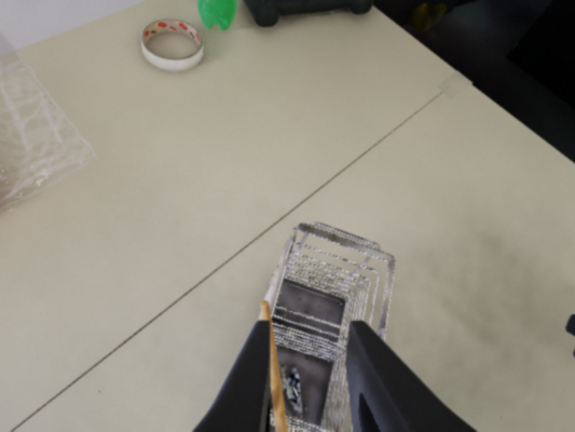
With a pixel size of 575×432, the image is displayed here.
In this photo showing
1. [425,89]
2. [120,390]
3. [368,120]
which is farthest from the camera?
[425,89]

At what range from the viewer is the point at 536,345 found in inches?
18.73

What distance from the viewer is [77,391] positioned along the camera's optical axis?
360 mm

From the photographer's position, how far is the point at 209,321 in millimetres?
412

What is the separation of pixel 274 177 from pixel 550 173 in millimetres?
415

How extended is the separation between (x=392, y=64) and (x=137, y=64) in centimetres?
38.8

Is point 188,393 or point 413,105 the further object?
point 413,105

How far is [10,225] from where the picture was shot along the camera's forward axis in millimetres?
416

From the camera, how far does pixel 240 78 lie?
1.898ft

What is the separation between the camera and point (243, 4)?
65.5 cm

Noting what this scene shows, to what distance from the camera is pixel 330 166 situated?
0.537m

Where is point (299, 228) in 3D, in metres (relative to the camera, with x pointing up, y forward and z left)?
(-0.010, 0.320, -0.009)

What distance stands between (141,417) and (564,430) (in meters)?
0.427

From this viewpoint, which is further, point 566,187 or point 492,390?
point 566,187

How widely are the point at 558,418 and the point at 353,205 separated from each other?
0.313 meters

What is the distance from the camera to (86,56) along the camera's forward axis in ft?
1.775

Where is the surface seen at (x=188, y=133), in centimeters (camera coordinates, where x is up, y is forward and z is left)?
(10.5, 51.6, 12.6)

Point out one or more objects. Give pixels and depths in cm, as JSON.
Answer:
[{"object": "wire basket", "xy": [299, 319], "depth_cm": 40.9}]
